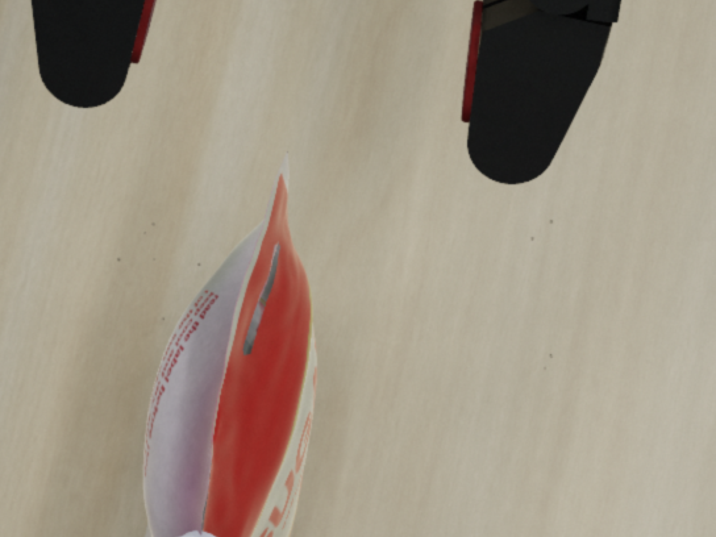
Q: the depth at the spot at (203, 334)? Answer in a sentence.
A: The spot at (203, 334) is at a depth of 100.3 cm.
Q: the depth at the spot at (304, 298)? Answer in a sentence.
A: The spot at (304, 298) is at a depth of 101.1 cm.
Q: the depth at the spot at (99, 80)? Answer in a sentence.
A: The spot at (99, 80) is at a depth of 97.4 cm.
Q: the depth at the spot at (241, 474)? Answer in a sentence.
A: The spot at (241, 474) is at a depth of 97.9 cm.
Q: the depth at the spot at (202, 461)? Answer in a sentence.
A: The spot at (202, 461) is at a depth of 96.4 cm.
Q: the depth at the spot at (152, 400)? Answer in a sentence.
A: The spot at (152, 400) is at a depth of 100.6 cm.
